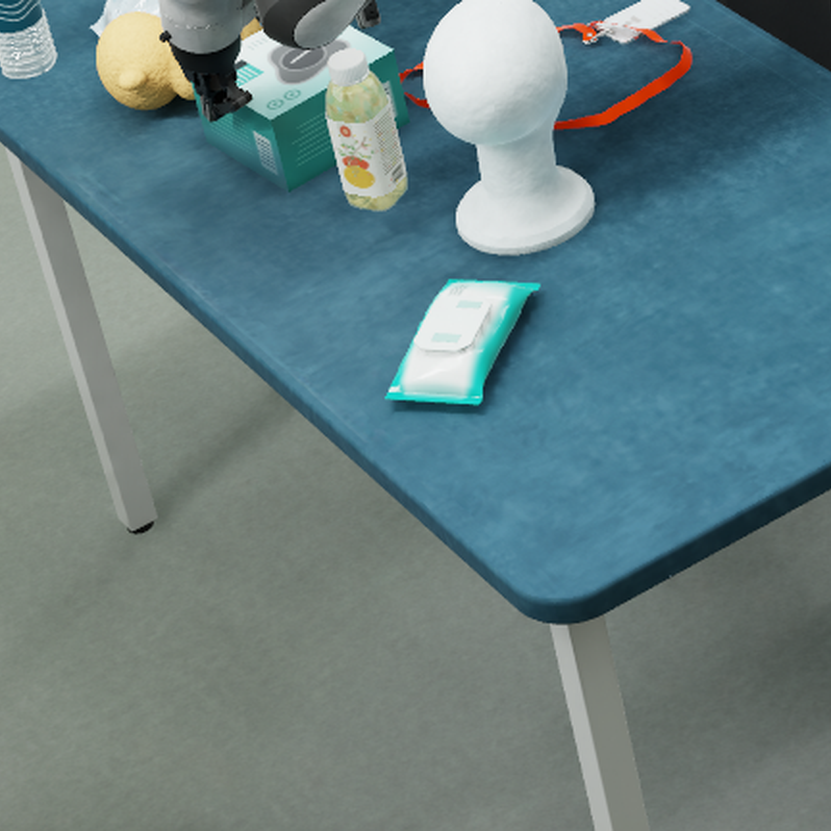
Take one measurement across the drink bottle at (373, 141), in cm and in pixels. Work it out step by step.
Physical size ≈ 6.8 cm
Opposite edges: (334, 151), (398, 136)
Size in the image = √((398 − 334)² + (151 − 136)²) = 66 px
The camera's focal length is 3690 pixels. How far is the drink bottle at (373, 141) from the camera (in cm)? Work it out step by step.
Distance = focal length × physical size / size in the image = 3690 × 6.8 / 66 = 380.2 cm
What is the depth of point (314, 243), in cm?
389.6
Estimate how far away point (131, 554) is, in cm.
472.7
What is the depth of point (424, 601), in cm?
452.7
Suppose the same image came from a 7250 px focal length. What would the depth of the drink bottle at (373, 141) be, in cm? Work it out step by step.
Distance = focal length × physical size / size in the image = 7250 × 6.8 / 66 = 747.0 cm
